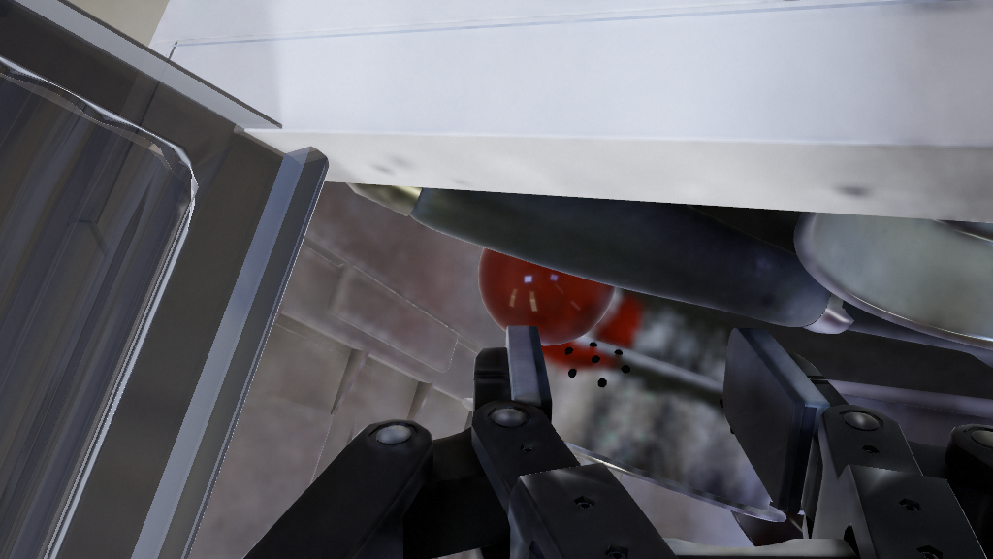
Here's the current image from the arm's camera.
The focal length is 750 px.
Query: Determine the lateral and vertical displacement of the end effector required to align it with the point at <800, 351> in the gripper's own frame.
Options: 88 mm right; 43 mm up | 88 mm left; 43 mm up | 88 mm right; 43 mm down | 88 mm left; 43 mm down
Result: 88 mm right; 43 mm down
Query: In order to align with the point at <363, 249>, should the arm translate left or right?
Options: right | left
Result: left
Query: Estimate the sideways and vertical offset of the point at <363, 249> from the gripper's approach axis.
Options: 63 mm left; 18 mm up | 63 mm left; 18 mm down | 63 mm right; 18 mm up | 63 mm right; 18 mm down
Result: 63 mm left; 18 mm up
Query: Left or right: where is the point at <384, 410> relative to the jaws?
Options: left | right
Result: left
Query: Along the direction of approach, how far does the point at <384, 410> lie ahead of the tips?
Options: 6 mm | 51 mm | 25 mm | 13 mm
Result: 51 mm
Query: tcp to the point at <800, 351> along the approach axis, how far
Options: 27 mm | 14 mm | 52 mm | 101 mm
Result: 101 mm
